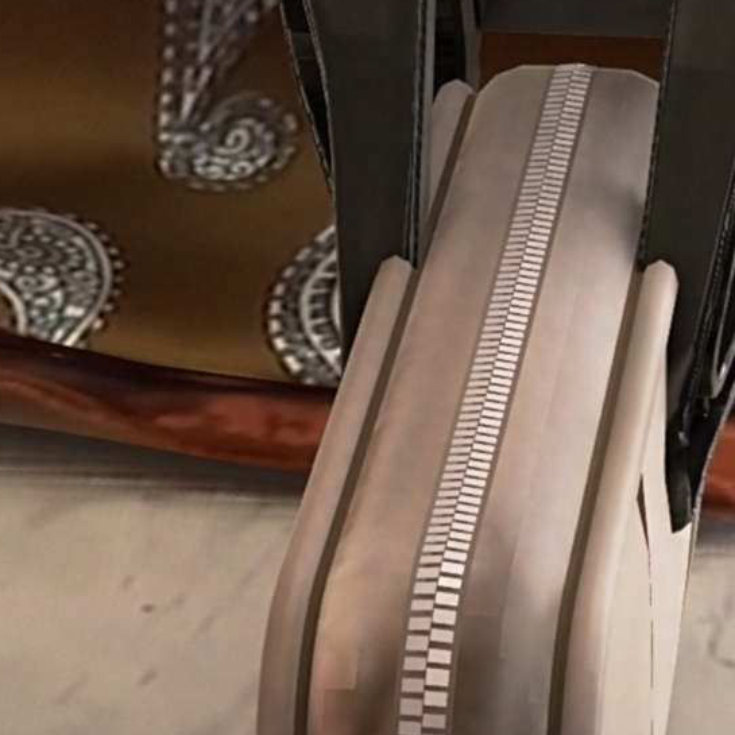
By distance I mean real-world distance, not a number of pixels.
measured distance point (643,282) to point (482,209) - 1.7cm
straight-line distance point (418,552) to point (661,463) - 4.5cm
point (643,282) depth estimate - 35.8cm
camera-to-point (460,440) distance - 33.0cm
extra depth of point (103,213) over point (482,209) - 32.0cm
